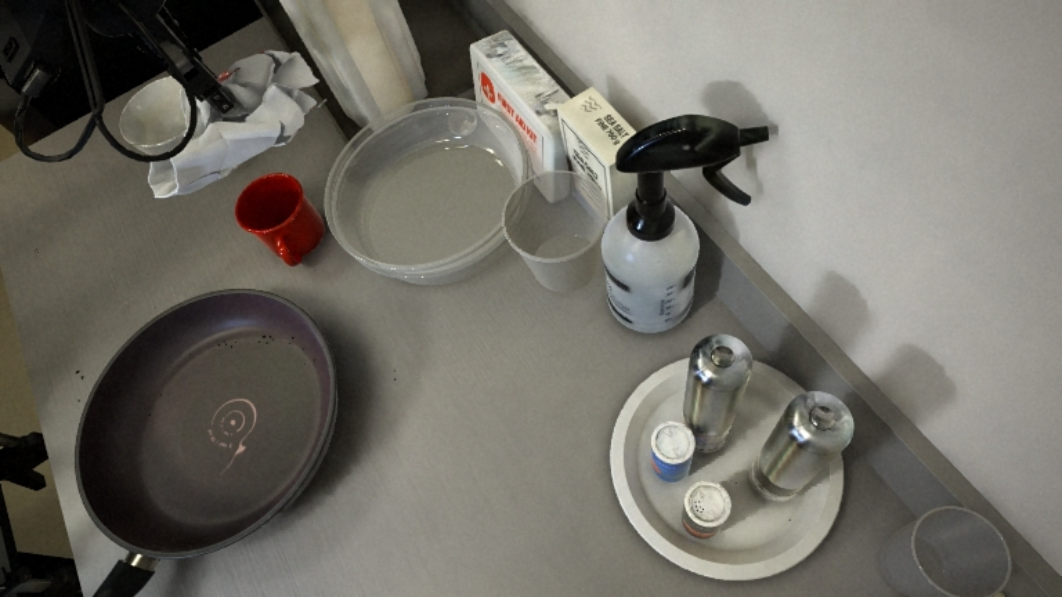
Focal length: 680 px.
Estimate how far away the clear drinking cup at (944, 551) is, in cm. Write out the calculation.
True span ≈ 10.7 cm
Opposite edges: (881, 551), (1009, 551)
Apparent span = 1009 - 881 = 128 px
Distance from the camera = focal length * true span / apparent span = 680 * 10.7 / 128 = 56.8 cm
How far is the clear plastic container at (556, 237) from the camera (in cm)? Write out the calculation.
True span ≈ 13.8 cm
Opposite edges: (541, 284), (564, 170)
Apparent span = sqrt((564 - 541)^2 + (284 - 170)^2) = 116 px
Distance from the camera = focal length * true span / apparent span = 680 * 13.8 / 116 = 80.9 cm
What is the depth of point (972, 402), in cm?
51.3
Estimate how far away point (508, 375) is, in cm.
79.4
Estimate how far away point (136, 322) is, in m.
0.911
